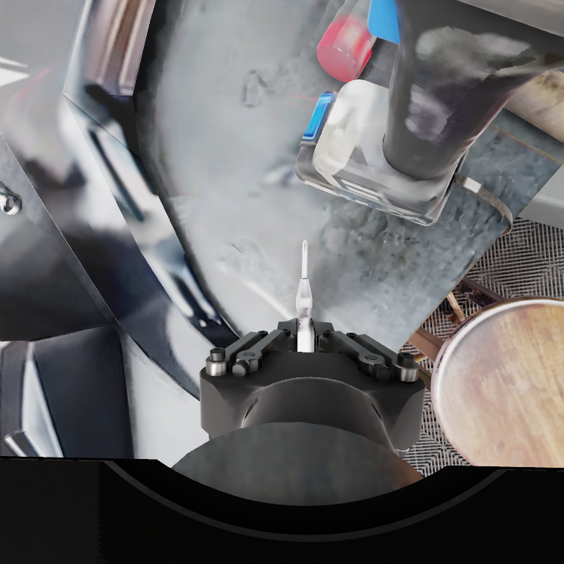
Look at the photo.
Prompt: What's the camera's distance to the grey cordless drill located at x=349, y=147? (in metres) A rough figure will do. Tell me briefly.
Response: Roughly 0.18 m.

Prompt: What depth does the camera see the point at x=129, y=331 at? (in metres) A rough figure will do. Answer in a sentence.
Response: The point at x=129, y=331 sits about 0.26 m away.

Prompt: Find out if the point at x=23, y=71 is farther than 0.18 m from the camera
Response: yes

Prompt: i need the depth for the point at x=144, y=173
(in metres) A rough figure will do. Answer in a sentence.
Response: It's roughly 0.26 m from the lens.

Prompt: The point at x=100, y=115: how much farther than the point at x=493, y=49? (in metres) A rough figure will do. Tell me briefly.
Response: 0.16 m farther.

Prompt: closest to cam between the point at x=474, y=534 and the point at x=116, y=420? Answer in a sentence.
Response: The closer one is the point at x=474, y=534.

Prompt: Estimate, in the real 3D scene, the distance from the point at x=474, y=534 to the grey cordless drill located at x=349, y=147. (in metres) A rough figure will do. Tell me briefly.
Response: 0.19 m

